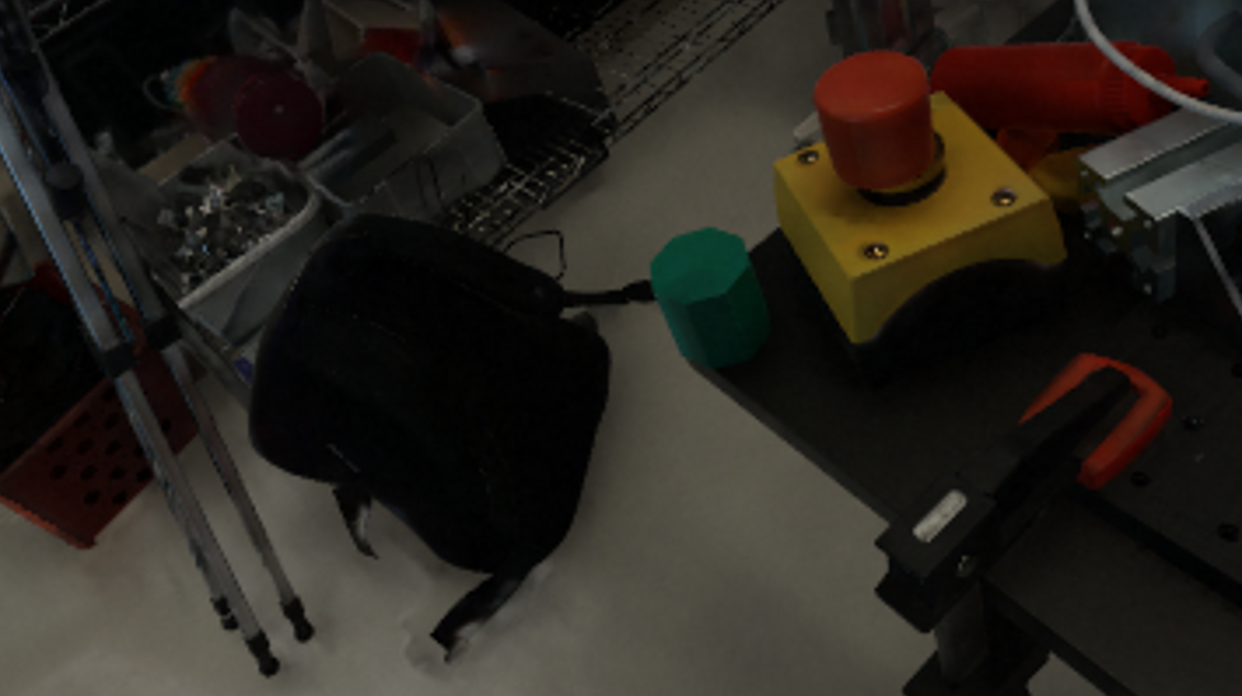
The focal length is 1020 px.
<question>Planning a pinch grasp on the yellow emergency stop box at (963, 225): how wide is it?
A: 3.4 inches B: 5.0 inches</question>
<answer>A</answer>
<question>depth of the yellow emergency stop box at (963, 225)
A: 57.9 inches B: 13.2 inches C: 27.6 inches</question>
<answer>B</answer>
